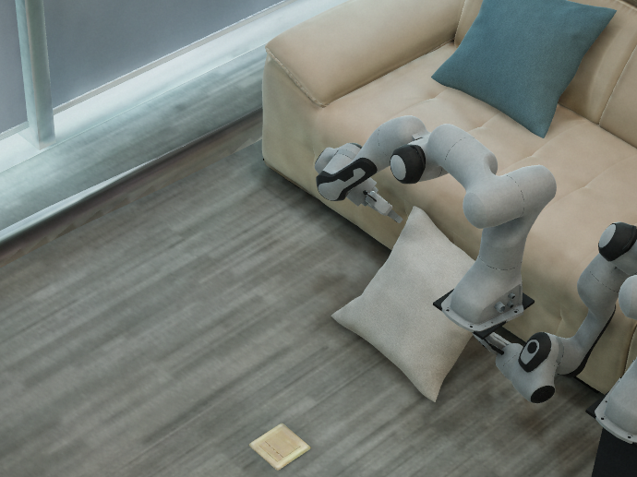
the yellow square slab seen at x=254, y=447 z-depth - 14 ft
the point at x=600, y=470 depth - 13 ft
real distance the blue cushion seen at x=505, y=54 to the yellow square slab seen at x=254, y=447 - 5 ft
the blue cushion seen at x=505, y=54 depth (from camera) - 15 ft
